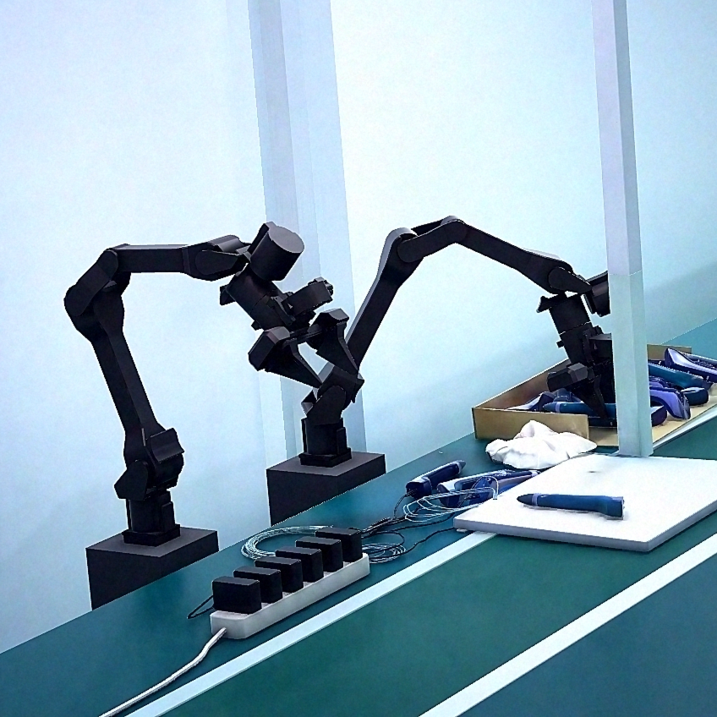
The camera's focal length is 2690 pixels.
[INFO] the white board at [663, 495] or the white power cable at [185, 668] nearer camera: the white power cable
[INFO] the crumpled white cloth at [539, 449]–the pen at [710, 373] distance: 0.5 metres
